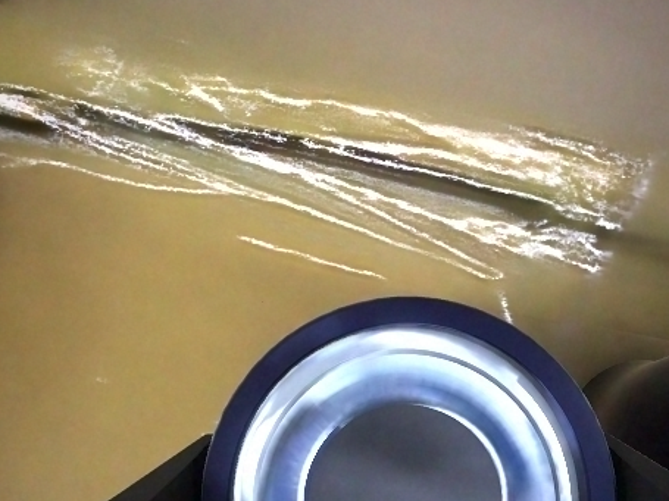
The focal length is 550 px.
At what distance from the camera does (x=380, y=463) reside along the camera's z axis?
8.9 centimetres

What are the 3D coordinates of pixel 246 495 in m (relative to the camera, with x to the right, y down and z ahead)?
(-0.014, 0.042, 0.090)

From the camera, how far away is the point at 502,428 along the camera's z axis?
0.09 metres

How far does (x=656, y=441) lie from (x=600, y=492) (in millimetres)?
89

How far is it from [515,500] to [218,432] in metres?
0.05

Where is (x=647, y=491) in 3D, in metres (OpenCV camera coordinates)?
(0.050, 0.038, 0.079)

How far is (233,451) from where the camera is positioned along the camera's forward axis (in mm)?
93

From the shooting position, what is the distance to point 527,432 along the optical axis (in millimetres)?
87

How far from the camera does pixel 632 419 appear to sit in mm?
173

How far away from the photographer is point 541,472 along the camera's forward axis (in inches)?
3.34

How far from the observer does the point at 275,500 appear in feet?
0.29

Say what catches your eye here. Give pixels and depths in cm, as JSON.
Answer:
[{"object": "silvery round disc", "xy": [352, 479], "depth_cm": 8.9}]

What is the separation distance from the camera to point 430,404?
9.0 centimetres
